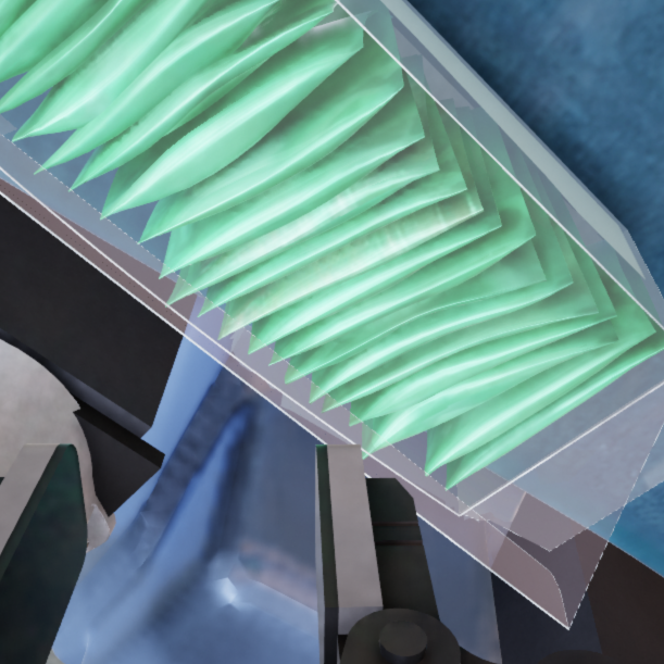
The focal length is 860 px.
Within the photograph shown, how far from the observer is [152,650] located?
483mm

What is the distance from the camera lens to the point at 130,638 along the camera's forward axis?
49.9cm

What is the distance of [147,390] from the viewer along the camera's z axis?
43.9cm

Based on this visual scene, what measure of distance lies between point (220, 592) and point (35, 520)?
35.7 centimetres

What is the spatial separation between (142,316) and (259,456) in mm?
111

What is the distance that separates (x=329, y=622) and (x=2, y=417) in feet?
1.021

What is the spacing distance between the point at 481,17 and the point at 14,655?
0.881 ft

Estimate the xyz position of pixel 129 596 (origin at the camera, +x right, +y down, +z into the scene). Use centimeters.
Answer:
(-12.8, 16.7, 54.1)

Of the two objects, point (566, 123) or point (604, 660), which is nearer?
point (604, 660)

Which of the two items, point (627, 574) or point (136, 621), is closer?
point (136, 621)

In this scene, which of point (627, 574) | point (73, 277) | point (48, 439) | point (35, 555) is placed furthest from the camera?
point (627, 574)

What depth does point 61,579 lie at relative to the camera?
0.407 feet

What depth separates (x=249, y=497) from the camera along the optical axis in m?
0.489

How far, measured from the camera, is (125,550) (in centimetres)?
55.6

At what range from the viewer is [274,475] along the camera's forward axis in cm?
50.8

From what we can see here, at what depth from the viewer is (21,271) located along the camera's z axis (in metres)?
0.430

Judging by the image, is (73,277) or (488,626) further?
(488,626)

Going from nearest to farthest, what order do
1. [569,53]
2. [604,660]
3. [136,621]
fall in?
[604,660]
[569,53]
[136,621]

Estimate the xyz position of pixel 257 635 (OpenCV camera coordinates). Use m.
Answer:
(-0.040, 0.161, 0.459)

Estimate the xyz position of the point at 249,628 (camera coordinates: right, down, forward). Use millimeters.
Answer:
(-44, 157, 456)

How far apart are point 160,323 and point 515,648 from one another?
383mm

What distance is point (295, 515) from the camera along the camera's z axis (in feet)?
1.618

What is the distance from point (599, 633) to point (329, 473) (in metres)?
0.557
